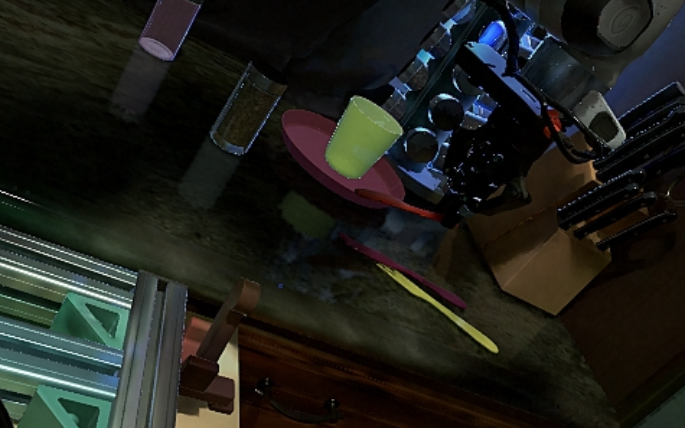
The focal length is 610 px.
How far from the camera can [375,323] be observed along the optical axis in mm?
550

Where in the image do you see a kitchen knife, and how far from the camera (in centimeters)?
[675, 133], 64.2 centimeters

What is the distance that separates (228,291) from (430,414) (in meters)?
0.289

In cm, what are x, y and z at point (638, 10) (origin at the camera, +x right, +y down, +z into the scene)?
(25.8, -17.7, 52.3)

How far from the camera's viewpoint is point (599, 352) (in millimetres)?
756

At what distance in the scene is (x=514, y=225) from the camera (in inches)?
31.43

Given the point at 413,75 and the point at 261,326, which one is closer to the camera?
the point at 261,326

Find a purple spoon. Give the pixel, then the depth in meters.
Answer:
(369, 251), 0.633 meters

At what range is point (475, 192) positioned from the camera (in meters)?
0.679

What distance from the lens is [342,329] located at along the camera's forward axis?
1.741ft

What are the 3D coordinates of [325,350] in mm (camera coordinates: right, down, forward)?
(-17, 135, 592)

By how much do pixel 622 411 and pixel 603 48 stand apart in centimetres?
42.3

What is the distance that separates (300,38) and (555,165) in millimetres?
431

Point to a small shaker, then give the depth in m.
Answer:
(250, 117), 0.627 m

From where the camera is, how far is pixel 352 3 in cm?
93.9

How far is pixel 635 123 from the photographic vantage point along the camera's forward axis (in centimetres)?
69.1

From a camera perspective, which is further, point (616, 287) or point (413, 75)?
point (413, 75)

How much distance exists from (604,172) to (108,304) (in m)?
0.565

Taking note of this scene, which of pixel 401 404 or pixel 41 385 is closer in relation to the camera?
pixel 41 385

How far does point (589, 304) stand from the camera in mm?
801
